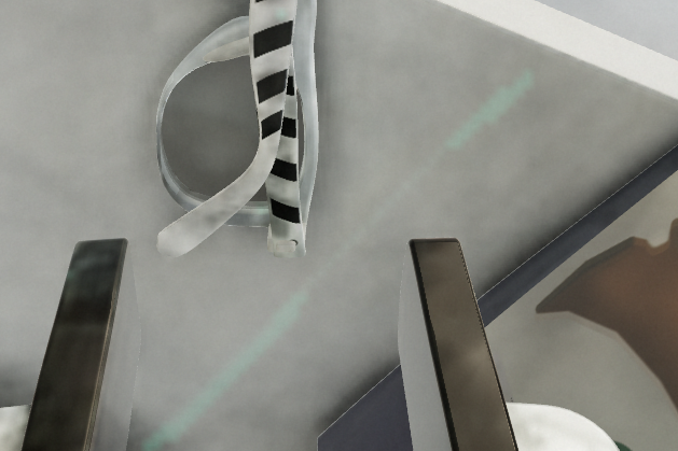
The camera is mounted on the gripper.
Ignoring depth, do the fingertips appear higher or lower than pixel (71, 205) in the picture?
lower
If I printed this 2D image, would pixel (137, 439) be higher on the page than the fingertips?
no
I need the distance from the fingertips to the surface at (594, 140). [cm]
~13.1 centimetres
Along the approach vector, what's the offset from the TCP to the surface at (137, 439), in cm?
~9.3 centimetres
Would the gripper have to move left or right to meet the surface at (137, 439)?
left
